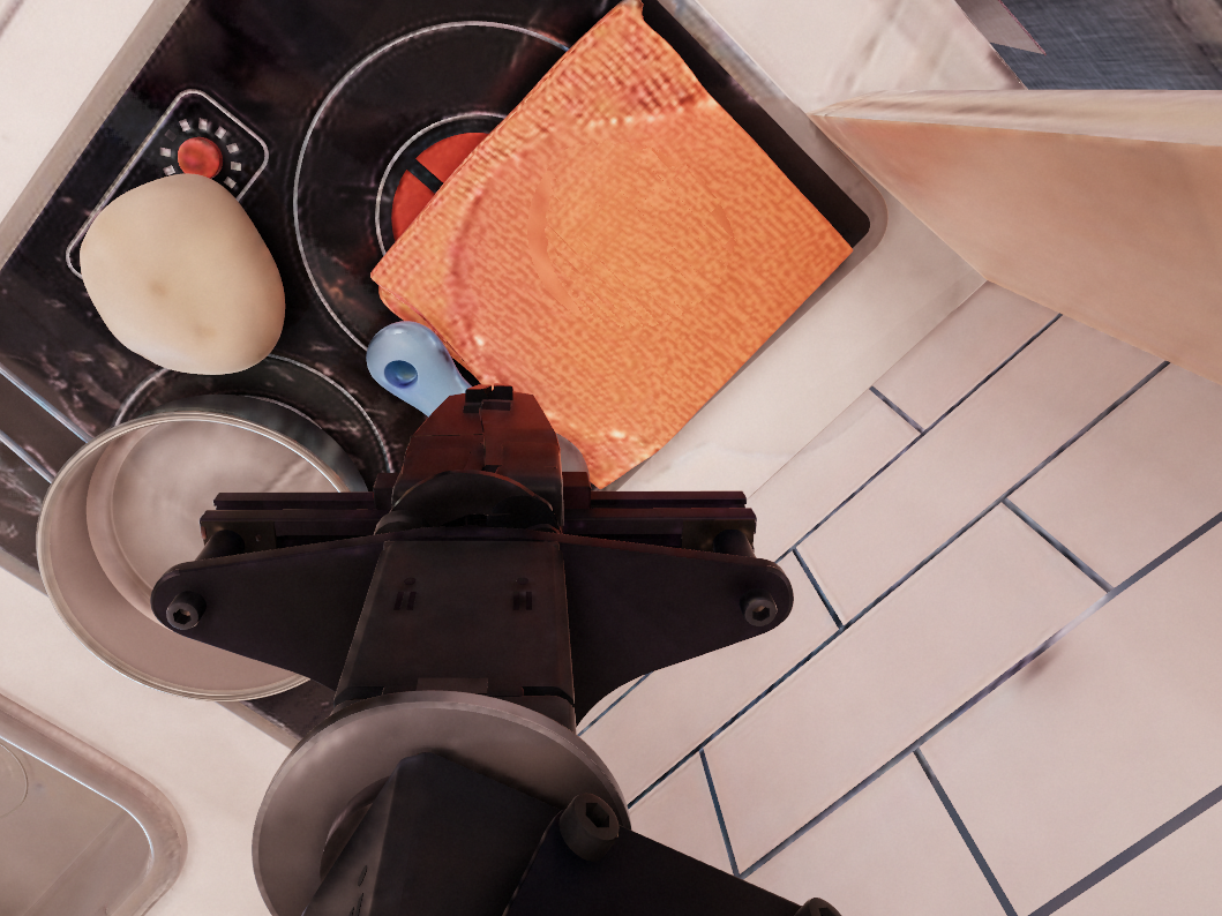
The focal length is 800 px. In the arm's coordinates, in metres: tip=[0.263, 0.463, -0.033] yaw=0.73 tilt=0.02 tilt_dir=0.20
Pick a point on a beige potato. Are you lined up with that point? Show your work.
Beige potato: at (144, 253)
Spot straight below the gripper: (496, 356)
Error right in the picture ≈ -0.086 m
Error up in the picture ≈ 0.037 m
Picture right, in the arm's axes = (cos(yaw), sin(yaw)) = (cos(0.73), sin(0.73)) = (0.745, 0.667)
Picture up, in the arm's axes = (-sin(yaw), cos(yaw)) = (-0.667, 0.745)
Move = error right * picture right + error up * picture up = -0.086 * (0.745, 0.667) + 0.037 * (-0.667, 0.745) = (-0.089, -0.030) m
Target = tip + move = (0.263, 0.463) + (-0.089, -0.030) = (0.174, 0.433) m
Distance to move = sqrt((-0.089)^2 + (-0.030)^2) = 0.094 m
Lined up (within 0.02 m)? 0.094 >= 0.02, so no
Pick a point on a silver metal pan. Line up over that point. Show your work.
Silver metal pan: at (104, 541)
Spot straight below the gripper: (496, 356)
Error right in the picture ≈ -0.130 m
Error up in the picture ≈ -0.065 m
Picture right, in the arm's axes = (cos(yaw), sin(yaw)) = (cos(0.73), sin(0.73)) = (0.745, 0.667)
Picture up, in the arm's axes = (-sin(yaw), cos(yaw)) = (-0.667, 0.745)
Move = error right * picture right + error up * picture up = -0.130 * (0.745, 0.667) + (-0.065) * (-0.667, 0.745) = (-0.053, -0.135) m
Target = tip + move = (0.263, 0.463) + (-0.053, -0.135) = (0.210, 0.328) m
Distance to move = sqrt((-0.053)^2 + (-0.135)^2) = 0.145 m
Already lined up (within 0.02 m)? 0.145 >= 0.02, so no
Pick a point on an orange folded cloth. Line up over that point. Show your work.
Orange folded cloth: at (668, 224)
Spot straight below the gripper: (496, 356)
Error right in the picture ≈ 0.050 m
Error up in the picture ≈ 0.039 m
Picture right, in the arm's axes = (cos(yaw), sin(yaw)) = (cos(0.73), sin(0.73)) = (0.745, 0.667)
Picture up, in the arm's axes = (-sin(yaw), cos(yaw)) = (-0.667, 0.745)
Move = error right * picture right + error up * picture up = 0.050 * (0.745, 0.667) + 0.039 * (-0.667, 0.745) = (0.011, 0.062) m
Target = tip + move = (0.263, 0.463) + (0.011, 0.062) = (0.274, 0.525) m
Distance to move = sqrt(0.011^2 + 0.062^2) = 0.063 m
Already lined up (within 0.02 m)? 0.063 >= 0.02, so no
